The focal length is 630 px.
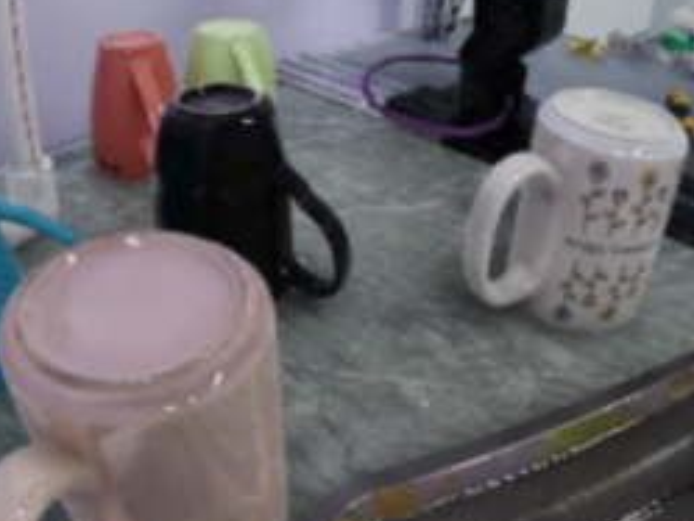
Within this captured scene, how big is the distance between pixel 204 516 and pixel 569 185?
0.757 ft

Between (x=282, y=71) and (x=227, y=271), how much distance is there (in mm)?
555

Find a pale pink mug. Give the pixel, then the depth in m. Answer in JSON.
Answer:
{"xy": [107, 369], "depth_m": 0.156}

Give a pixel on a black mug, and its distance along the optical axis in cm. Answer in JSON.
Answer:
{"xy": [218, 149], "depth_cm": 29.7}

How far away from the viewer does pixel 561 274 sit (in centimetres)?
32.9

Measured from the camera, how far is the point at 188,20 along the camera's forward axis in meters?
0.626

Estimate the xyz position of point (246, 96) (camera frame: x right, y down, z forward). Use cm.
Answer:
(-5.5, -8.8, 32.7)

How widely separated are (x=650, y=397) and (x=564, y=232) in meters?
0.098

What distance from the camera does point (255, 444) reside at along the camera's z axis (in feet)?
0.592

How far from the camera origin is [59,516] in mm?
234

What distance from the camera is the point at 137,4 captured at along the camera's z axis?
0.570 metres

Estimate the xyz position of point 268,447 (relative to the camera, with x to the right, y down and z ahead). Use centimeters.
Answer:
(-2.5, 5.9, 19.1)

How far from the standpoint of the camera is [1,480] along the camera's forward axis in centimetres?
13.7

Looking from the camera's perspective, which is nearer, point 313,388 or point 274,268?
point 313,388

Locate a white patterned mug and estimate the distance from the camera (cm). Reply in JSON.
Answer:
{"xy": [617, 182], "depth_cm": 28.8}

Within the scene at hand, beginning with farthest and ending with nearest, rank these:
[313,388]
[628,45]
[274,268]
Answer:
[628,45], [274,268], [313,388]

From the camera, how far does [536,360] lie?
326 millimetres

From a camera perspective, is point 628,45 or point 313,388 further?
point 628,45

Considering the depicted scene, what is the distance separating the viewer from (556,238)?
1.056ft

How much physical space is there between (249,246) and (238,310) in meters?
0.158
